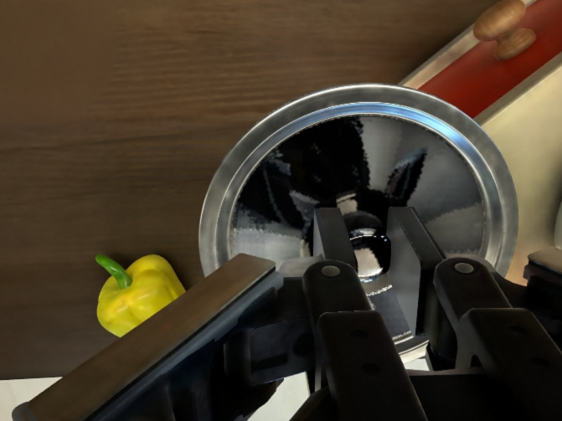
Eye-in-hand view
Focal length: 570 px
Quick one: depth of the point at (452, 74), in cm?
About 28.0 centimetres
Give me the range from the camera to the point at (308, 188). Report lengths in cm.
About 16.8 centimetres
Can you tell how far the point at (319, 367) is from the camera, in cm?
About 10.5 centimetres
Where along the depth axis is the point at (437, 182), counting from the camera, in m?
About 0.170 metres
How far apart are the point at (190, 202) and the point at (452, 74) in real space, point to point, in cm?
About 16.0 centimetres
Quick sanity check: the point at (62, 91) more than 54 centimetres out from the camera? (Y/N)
N
